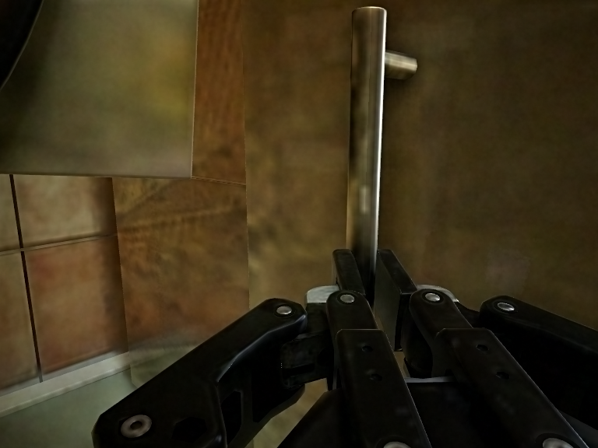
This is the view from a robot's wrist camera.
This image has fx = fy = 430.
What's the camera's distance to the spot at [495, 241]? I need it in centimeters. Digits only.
15.1
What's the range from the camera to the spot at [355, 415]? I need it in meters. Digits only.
0.073
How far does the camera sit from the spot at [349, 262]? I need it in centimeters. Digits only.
14.9
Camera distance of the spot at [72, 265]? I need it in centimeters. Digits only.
83.5
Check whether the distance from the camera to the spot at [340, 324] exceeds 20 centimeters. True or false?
false
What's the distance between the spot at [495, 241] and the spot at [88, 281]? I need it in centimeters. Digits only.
87.4
